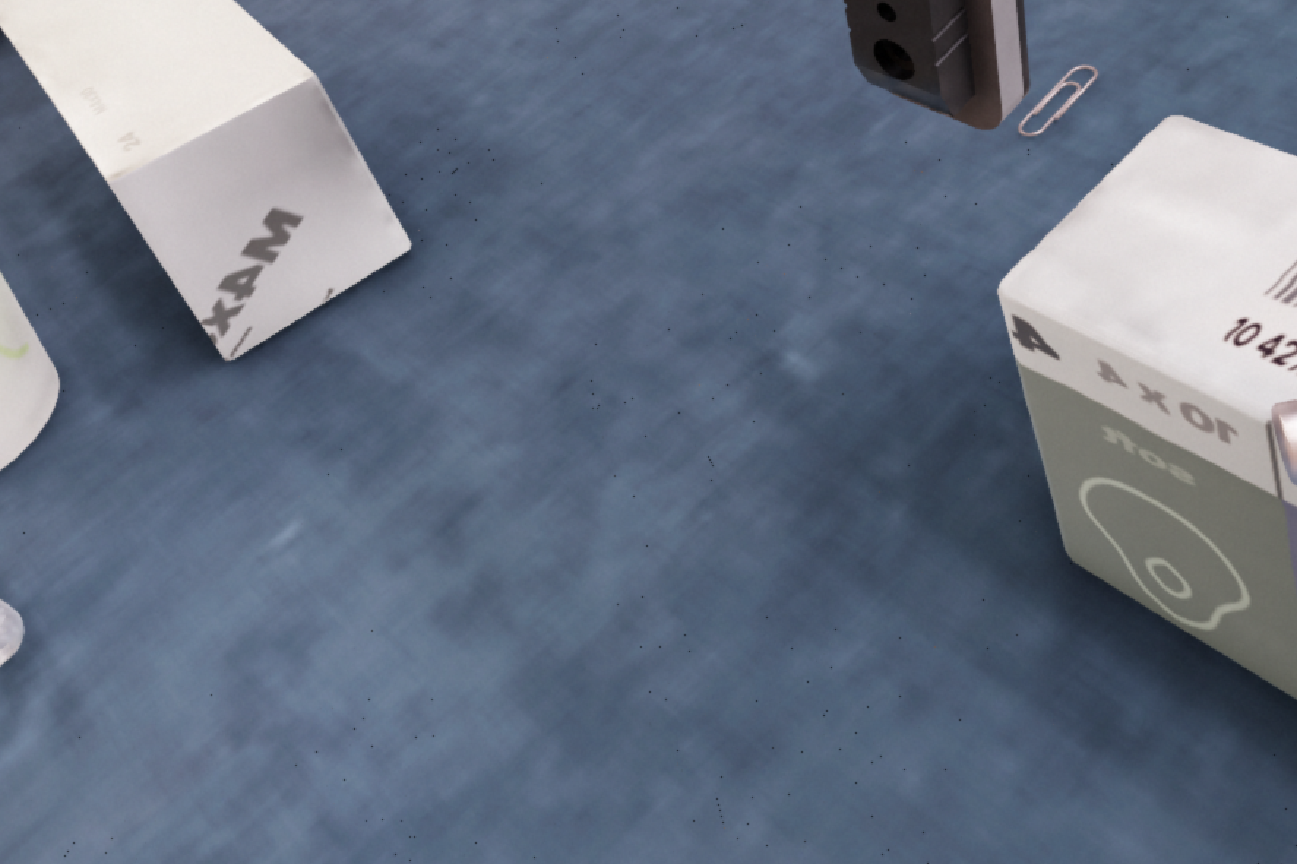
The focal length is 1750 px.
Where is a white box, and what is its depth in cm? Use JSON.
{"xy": [148, 21], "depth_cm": 47.1}
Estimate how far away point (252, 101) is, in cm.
42.4
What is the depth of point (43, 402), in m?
0.451
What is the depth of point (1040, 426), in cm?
30.3
